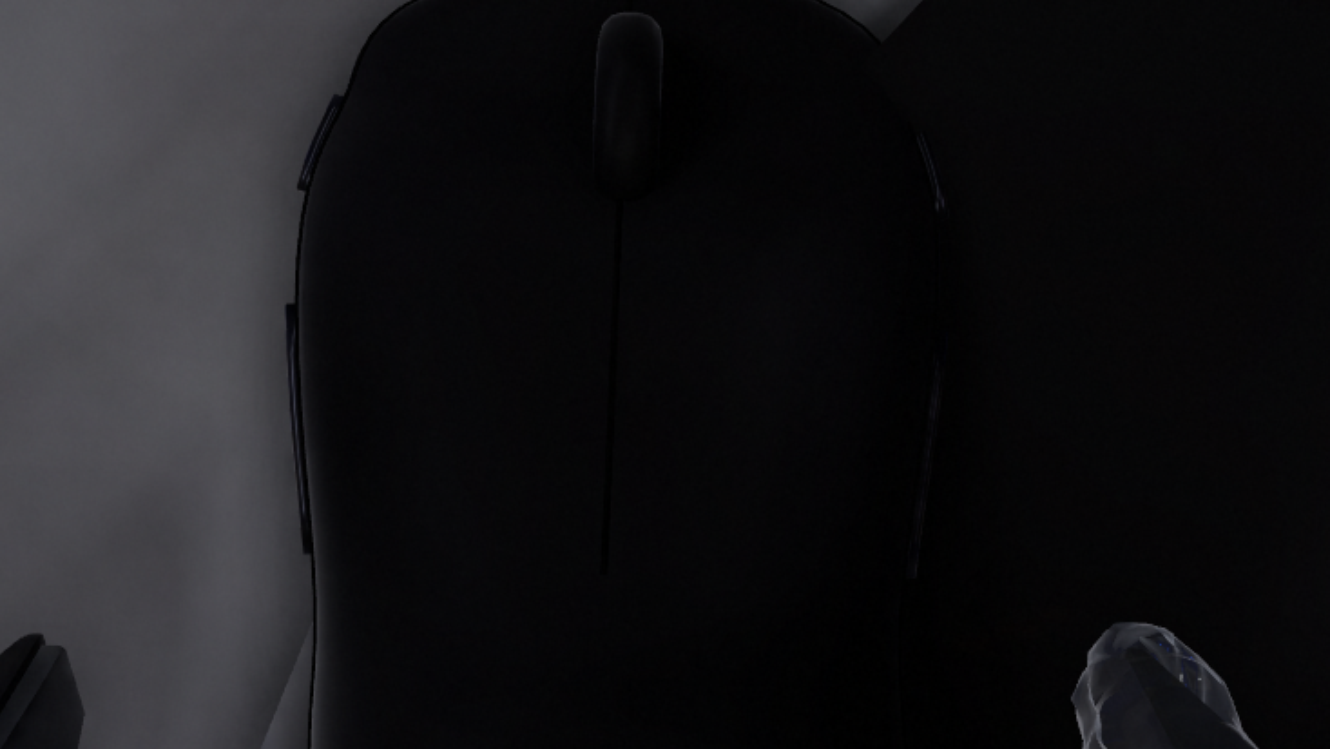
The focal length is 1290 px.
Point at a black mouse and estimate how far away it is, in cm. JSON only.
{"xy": [611, 176], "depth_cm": 11.6}
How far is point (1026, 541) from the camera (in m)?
0.133
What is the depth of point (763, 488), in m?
0.111
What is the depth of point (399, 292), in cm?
11.6
